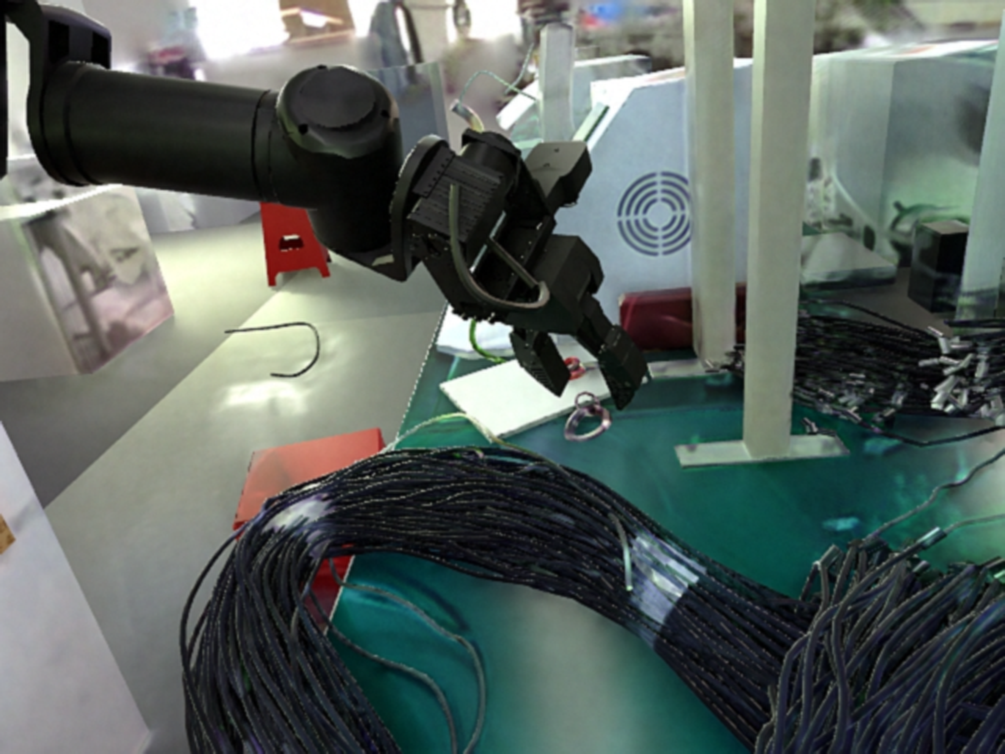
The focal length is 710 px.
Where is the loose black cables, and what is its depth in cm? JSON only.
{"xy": [991, 390], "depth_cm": 57.7}
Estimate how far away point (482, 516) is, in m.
0.50
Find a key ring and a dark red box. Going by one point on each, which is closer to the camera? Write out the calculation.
Key ring: pixel (589, 412), depth ≈ 68.8 cm
Dark red box: pixel (655, 316), depth ≈ 79.1 cm
Depths: 68.8 < 79.1
Answer: key ring
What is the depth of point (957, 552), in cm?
47.0
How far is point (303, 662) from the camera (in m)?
0.37
